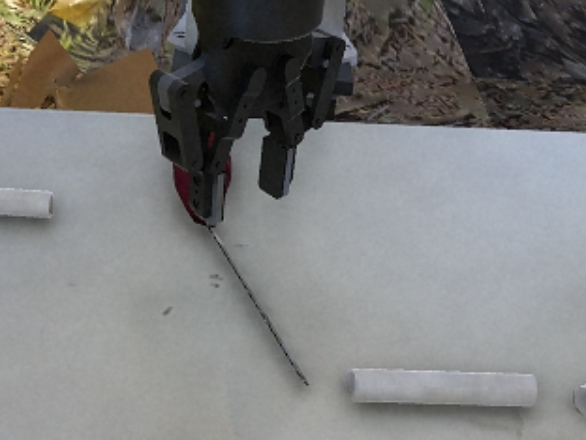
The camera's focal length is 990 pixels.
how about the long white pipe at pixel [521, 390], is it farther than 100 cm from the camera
nope
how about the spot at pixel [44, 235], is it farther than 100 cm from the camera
nope
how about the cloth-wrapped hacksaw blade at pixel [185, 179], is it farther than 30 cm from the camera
yep
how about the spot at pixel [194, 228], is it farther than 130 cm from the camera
nope
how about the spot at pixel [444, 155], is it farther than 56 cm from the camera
yep
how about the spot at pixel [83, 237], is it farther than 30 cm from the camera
yep
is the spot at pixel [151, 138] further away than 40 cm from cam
yep
